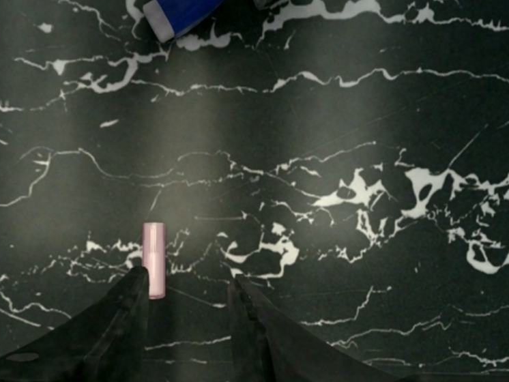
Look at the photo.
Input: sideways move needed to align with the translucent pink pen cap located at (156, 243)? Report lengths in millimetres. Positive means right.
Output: -19
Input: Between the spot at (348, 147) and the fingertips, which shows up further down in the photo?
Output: the fingertips
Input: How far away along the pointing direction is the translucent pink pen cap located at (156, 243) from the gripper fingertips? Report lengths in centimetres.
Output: 4.8
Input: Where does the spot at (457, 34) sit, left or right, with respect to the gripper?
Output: right
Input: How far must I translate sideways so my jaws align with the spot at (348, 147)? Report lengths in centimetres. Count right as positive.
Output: 8.4
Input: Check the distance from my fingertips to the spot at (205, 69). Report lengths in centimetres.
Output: 12.1
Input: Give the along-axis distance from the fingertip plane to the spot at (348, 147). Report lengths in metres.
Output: 0.093
